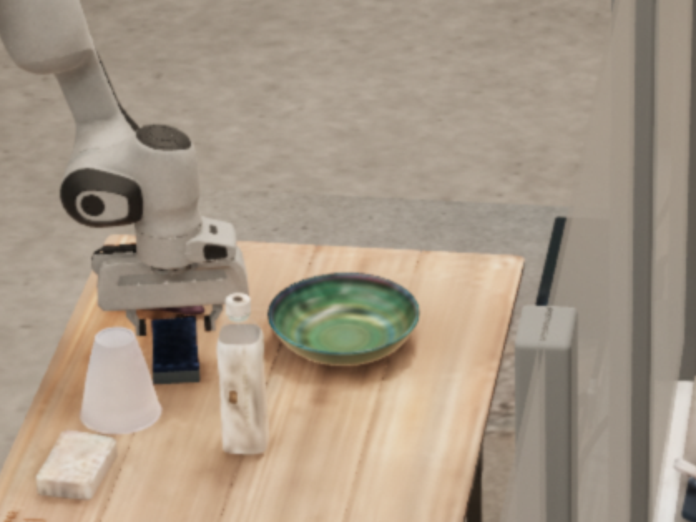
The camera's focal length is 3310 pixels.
the translucent white cup near (x=120, y=389) z distance from camera: 427 cm.
dist the dark rectangular block near (x=173, y=359) to the off-white sponge near (x=77, y=451): 24 cm.
sensor-to-off-white sponge near (x=77, y=451) distance: 421 cm.
depth at the translucent bottle near (x=251, y=429): 421 cm.
